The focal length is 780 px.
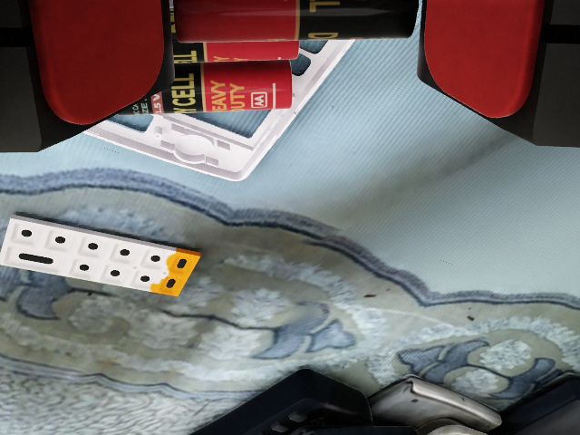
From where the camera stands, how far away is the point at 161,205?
0.262m

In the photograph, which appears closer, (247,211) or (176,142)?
(176,142)

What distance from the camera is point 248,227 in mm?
275

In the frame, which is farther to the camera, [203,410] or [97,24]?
[203,410]

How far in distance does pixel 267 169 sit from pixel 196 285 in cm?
6.7

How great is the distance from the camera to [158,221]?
26.8cm

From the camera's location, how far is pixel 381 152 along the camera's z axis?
0.830 feet

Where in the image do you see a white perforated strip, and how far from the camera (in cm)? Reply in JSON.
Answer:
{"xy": [20, 236], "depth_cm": 26.4}

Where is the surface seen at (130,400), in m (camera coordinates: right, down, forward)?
(-0.073, 0.084, 0.359)

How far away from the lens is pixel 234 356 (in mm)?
339

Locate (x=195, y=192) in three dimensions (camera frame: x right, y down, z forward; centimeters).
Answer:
(-3.1, -0.8, 25.9)

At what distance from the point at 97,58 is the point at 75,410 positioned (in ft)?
0.877

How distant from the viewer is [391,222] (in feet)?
0.919

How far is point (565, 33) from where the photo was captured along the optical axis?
125mm

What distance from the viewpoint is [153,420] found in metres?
0.376

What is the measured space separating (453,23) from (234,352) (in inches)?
8.86

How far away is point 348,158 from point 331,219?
0.100 ft
